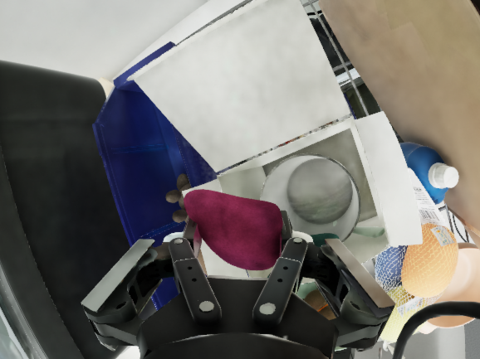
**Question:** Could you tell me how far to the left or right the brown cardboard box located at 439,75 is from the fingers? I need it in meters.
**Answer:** 0.157 to the right

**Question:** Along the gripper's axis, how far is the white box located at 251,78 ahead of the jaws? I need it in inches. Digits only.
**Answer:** 1.5

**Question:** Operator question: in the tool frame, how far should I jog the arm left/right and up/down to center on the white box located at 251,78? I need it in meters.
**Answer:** 0.009 to the right, then 0.097 up

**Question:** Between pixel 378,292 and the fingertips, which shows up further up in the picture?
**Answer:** the fingertips

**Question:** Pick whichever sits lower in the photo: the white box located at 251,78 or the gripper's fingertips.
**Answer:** the gripper's fingertips

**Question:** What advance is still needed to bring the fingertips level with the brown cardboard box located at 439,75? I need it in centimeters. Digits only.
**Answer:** 1.6

